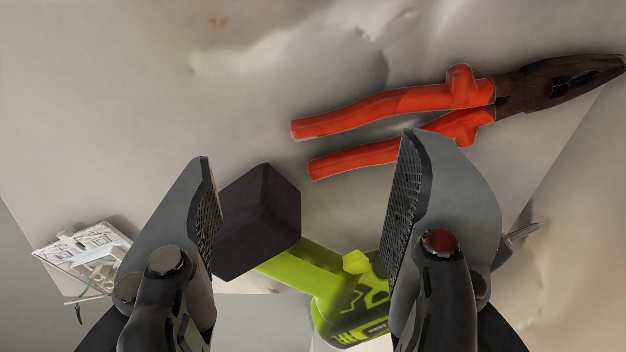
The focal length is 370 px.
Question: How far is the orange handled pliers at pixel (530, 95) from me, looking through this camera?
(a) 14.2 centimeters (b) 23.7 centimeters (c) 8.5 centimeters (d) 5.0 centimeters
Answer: (b)

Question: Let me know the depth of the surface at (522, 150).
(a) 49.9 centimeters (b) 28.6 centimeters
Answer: (b)

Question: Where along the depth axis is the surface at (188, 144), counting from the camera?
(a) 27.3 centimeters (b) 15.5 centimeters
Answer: (a)

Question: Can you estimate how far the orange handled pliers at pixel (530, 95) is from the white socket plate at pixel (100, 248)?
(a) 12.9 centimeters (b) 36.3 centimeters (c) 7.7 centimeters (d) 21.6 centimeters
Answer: (b)

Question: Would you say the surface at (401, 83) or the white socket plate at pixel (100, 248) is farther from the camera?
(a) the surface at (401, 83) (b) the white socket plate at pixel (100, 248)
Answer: (b)

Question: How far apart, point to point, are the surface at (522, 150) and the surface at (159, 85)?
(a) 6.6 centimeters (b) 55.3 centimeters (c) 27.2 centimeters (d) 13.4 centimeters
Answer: (c)

